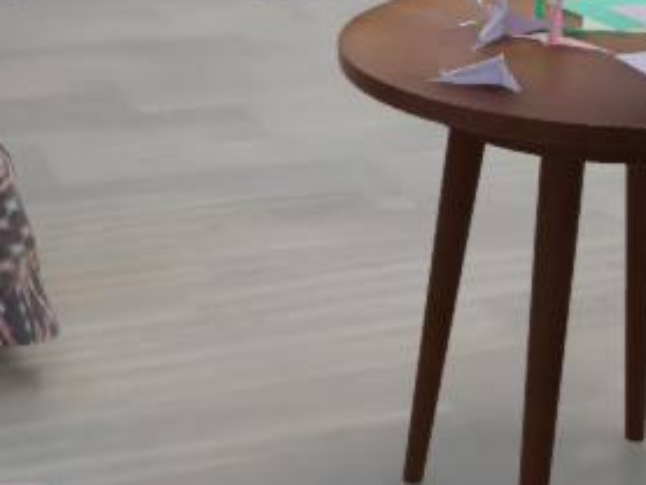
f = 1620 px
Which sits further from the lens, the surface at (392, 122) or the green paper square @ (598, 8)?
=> the surface at (392, 122)
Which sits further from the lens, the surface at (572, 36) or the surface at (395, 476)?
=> the surface at (395, 476)
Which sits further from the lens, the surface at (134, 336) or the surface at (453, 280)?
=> the surface at (134, 336)
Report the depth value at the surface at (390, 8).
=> 187 centimetres
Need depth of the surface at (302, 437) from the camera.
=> 215 centimetres
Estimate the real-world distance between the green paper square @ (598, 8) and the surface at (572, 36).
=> 12 centimetres
